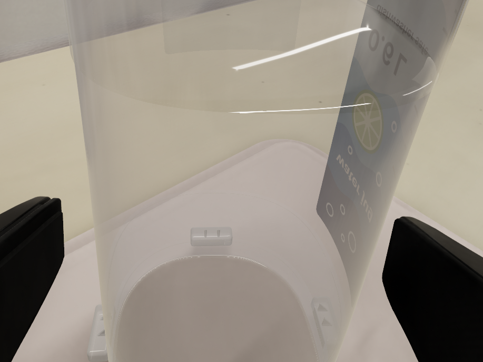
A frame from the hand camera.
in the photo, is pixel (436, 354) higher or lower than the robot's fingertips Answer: lower
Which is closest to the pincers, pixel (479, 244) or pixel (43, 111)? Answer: pixel (479, 244)
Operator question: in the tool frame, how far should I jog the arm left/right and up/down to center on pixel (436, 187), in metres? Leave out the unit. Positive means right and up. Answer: [+0.135, -0.047]
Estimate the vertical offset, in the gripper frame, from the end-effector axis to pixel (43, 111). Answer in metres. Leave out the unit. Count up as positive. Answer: -0.012
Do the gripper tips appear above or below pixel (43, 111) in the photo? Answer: below
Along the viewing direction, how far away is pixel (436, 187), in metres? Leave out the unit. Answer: 0.258
